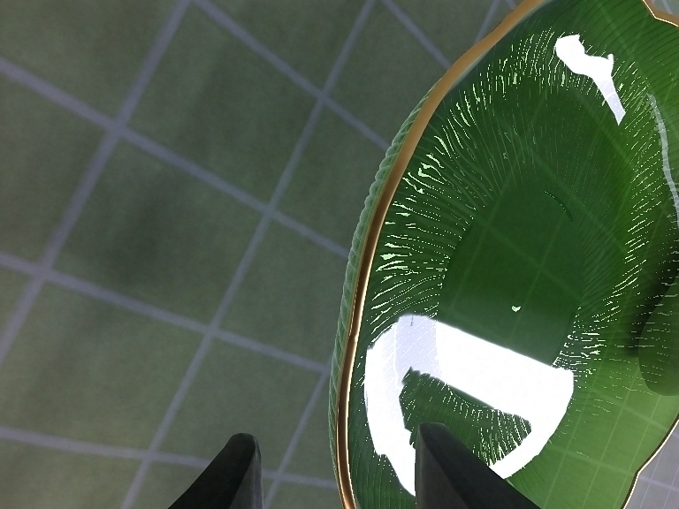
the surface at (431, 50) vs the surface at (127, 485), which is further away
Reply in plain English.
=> I'd go with the surface at (431, 50).
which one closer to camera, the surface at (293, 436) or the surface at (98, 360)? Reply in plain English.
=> The surface at (98, 360) is in front.
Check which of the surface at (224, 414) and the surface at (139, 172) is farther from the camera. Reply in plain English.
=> Probably the surface at (224, 414).
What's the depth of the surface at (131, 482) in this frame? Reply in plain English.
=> Its depth is about 14.0 cm.
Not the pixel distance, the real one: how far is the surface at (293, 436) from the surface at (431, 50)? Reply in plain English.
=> I get 14.4 cm.
